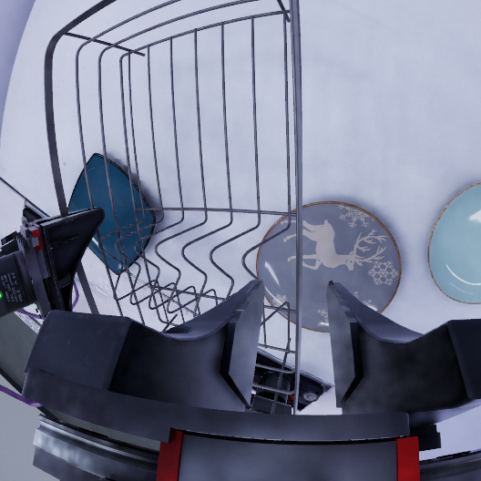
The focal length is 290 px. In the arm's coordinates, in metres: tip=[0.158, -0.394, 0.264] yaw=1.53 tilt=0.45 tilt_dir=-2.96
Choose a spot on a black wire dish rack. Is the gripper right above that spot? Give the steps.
Black wire dish rack: at (299, 256)
Going straight down, the gripper lands at: (320, 181)
Offset right in the image ≈ -0.002 m
Offset up in the image ≈ -0.005 m
Image right, in the arm's axes = (cos(yaw), sin(yaw)) = (cos(1.53), sin(1.53)) = (0.041, 0.999)
Image up, in the arm's axes = (-sin(yaw), cos(yaw)) = (-0.999, 0.041)
Move = offset right × image right + offset up × image up = -0.002 × (0.041, 0.999) + (-0.005) × (-0.999, 0.041) = (0.005, -0.002) m
New position = tip + move = (0.158, -0.394) + (0.005, -0.002) = (0.163, -0.396) m
Length of the move = √(0.005² + (-0.002)²) = 0.005 m
Lined up (within 0.02 m)? 0.005 < 0.02, so yes
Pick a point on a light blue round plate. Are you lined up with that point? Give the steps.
Light blue round plate: at (469, 258)
Going straight down, the gripper lands at: (320, 181)
Offset right in the image ≈ 0.237 m
Offset up in the image ≈ -0.094 m
Image right, in the arm's axes = (cos(yaw), sin(yaw)) = (cos(1.53), sin(1.53)) = (0.041, 0.999)
Image up, in the arm's axes = (-sin(yaw), cos(yaw)) = (-0.999, 0.041)
Move = offset right × image right + offset up × image up = 0.237 × (0.041, 0.999) + (-0.094) × (-0.999, 0.041) = (0.104, 0.233) m
New position = tip + move = (0.158, -0.394) + (0.104, 0.233) = (0.262, -0.161) m
Length of the move = √(0.104² + 0.233²) = 0.255 m
Lined up (within 0.02 m)? 0.255 ≥ 0.02, so no
